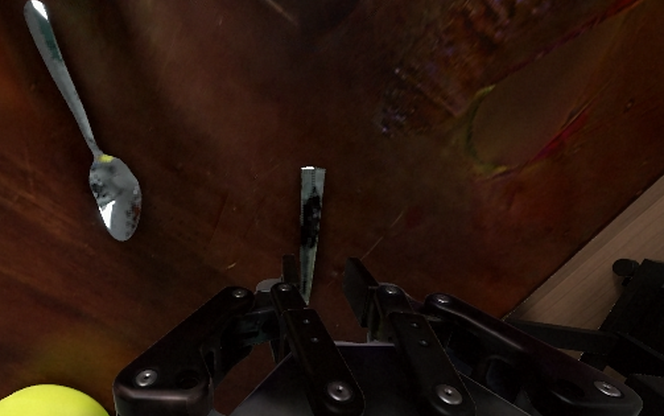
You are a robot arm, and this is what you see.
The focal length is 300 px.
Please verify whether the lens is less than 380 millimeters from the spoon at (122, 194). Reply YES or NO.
YES
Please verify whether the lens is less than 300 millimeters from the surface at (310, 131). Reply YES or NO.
YES
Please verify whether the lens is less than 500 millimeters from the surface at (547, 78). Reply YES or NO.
YES
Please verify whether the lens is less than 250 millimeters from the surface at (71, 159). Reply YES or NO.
YES
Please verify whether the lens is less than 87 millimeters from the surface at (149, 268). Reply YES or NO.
NO
